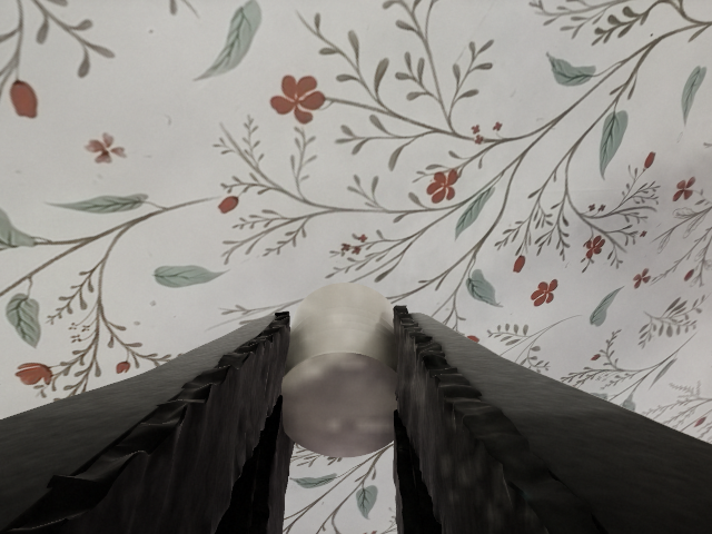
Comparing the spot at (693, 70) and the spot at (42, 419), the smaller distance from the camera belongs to the spot at (42, 419).
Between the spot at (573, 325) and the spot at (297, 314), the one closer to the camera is the spot at (297, 314).
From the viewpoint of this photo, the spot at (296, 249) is 194 mm away.
